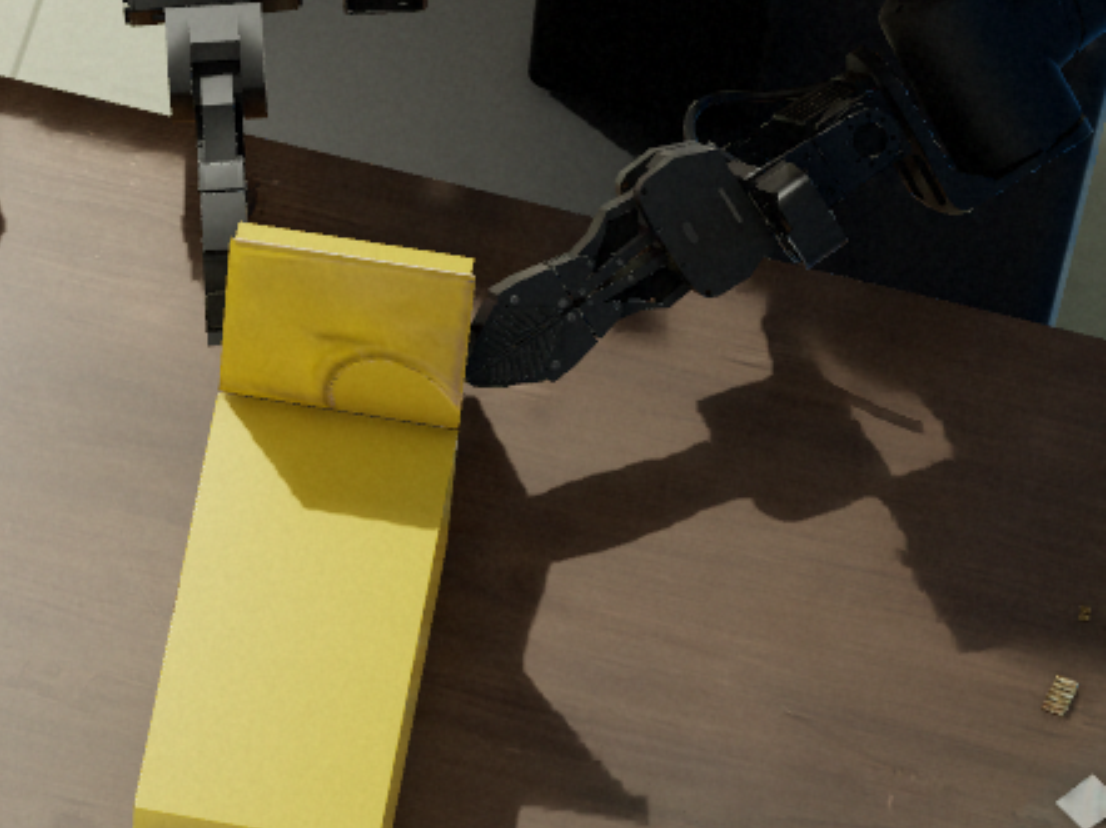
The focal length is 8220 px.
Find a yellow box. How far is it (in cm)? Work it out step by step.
Location: (294, 571)
Edges: (183, 567), (432, 610)
Size in the image = sqrt((432 - 183)^2 + (610 - 567)^2) = 253 px
Real size ≈ 14.1 cm
Depth = focal length * real size / size in the image = 8220 * 14.1 / 253 = 458.1 cm
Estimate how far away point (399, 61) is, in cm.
534.3
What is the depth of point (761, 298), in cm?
471.5
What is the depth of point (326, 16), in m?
5.361
